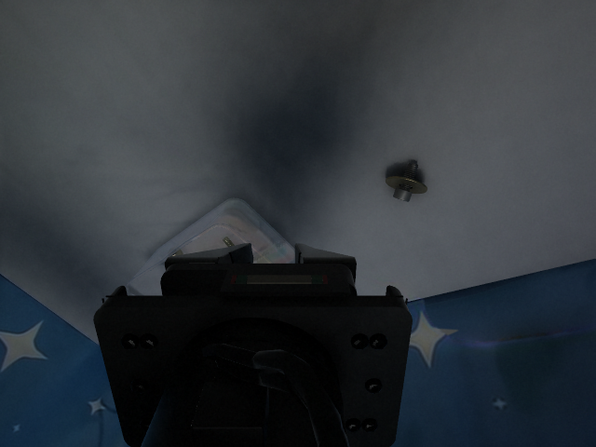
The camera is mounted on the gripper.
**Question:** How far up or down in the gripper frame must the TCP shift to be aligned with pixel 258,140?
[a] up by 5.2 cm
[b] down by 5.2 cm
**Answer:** [a] up by 5.2 cm

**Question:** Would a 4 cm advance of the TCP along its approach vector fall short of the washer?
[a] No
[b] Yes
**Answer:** [b] Yes

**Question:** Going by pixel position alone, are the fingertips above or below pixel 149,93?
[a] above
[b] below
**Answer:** [b] below

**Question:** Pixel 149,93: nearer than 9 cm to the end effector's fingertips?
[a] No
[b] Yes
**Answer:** [a] No

